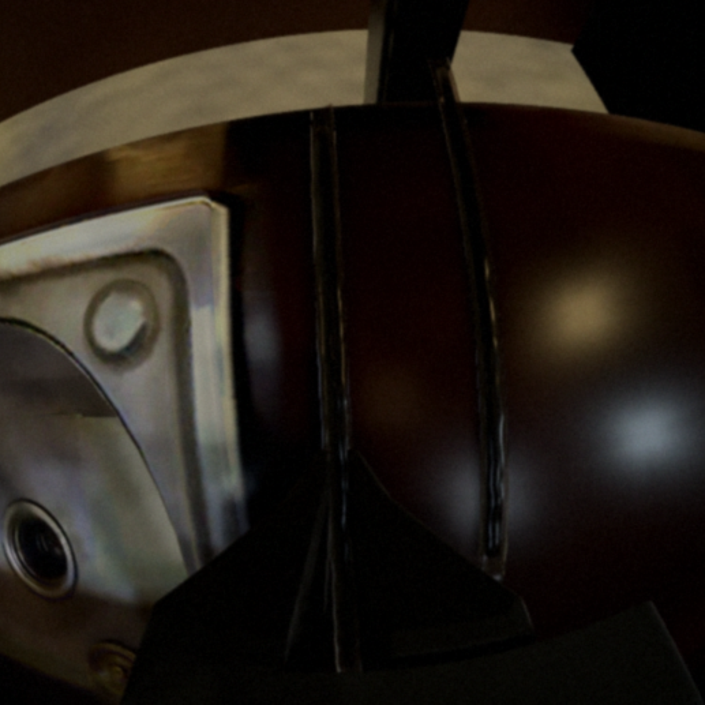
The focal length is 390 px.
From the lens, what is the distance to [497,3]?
0.95m

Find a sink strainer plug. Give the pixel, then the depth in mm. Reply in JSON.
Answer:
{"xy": [102, 663], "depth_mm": 252}

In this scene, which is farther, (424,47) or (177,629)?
(424,47)

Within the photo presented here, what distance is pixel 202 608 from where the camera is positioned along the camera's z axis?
42 mm

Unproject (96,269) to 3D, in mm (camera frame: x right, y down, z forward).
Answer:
(-104, -31, 132)

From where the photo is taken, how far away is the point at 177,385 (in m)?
0.12

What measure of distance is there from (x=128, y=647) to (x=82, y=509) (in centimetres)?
14.9

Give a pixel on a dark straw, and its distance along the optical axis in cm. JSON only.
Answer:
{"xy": [488, 297], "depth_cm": 12.4}

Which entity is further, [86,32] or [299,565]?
[86,32]

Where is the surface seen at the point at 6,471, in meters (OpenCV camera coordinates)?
(-0.353, 0.138, 0.280)

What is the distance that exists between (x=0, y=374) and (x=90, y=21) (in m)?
1.37

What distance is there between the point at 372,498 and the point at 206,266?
0.10 metres

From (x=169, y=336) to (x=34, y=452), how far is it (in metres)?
0.31

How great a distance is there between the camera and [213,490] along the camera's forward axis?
11.7cm

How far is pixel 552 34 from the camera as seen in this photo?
108.2 centimetres

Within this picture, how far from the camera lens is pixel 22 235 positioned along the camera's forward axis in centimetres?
12.6

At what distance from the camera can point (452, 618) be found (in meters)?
0.04

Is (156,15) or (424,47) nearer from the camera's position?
(424,47)

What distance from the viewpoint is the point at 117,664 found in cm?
25.5
